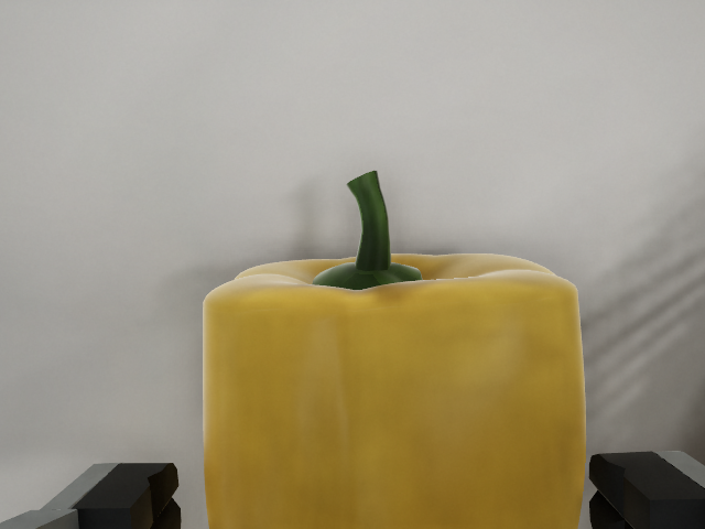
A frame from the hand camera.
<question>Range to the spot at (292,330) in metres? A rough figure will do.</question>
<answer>About 0.06 metres.</answer>
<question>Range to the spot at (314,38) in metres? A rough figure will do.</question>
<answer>About 0.10 metres.</answer>
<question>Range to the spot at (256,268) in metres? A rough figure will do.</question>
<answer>About 0.09 metres.</answer>
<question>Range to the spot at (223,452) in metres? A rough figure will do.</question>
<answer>About 0.06 metres.</answer>
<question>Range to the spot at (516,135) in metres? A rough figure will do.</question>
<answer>About 0.11 metres.</answer>
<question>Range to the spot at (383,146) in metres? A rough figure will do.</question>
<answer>About 0.11 metres.</answer>
